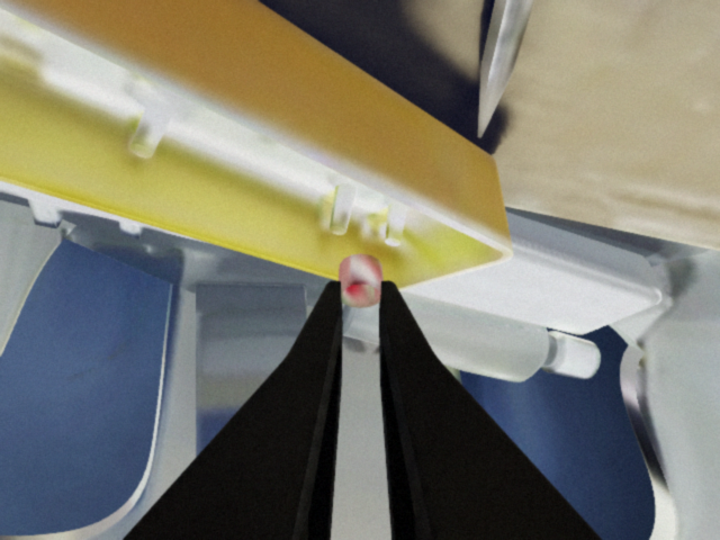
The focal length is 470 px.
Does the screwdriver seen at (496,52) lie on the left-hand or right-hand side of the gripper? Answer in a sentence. The screwdriver seen at (496,52) is positioned to the gripper's right.
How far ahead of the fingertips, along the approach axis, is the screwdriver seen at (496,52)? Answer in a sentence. Projected onto the approach axis, the distance from the fingertips to the screwdriver seen at (496,52) comes to 0.8in.
